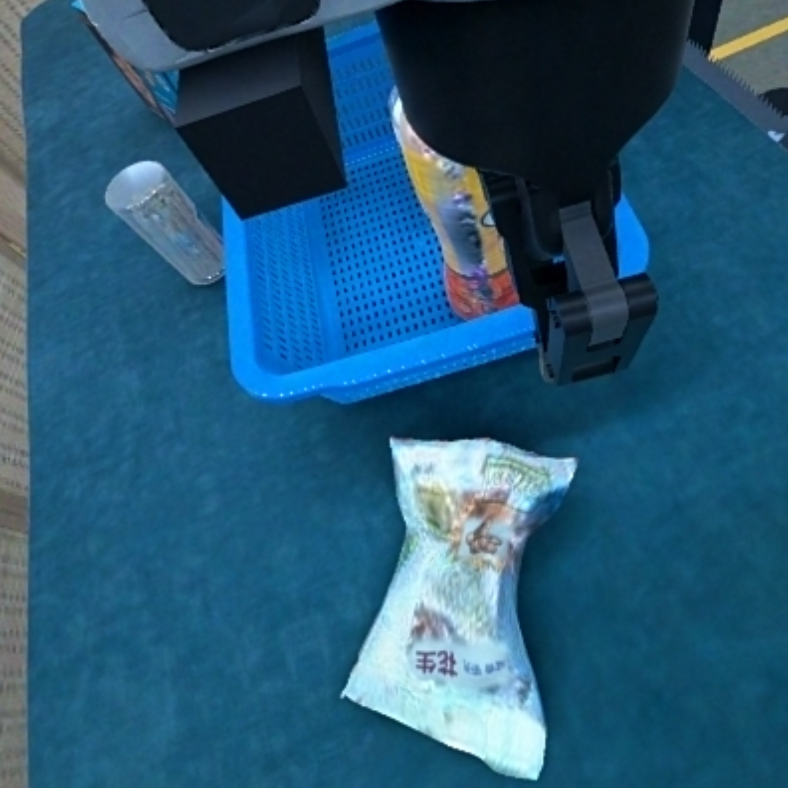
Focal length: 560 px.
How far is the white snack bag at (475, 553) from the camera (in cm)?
31.5
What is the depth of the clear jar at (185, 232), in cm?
50.1
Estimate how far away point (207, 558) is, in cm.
41.4
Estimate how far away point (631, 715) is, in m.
0.313
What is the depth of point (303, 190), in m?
0.120
